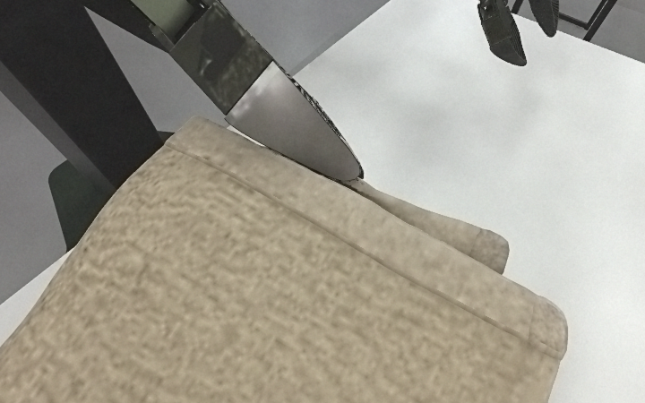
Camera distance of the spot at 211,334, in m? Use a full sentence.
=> The scene depth at the spot at 211,334 is 0.119 m.
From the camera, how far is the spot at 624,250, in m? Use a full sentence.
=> The distance between the camera and the spot at 624,250 comes out to 0.359 m.
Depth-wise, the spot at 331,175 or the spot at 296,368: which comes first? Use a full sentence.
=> Weighing the spot at 331,175 against the spot at 296,368 for camera distance, the nearer is the spot at 296,368.
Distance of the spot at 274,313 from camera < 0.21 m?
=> yep
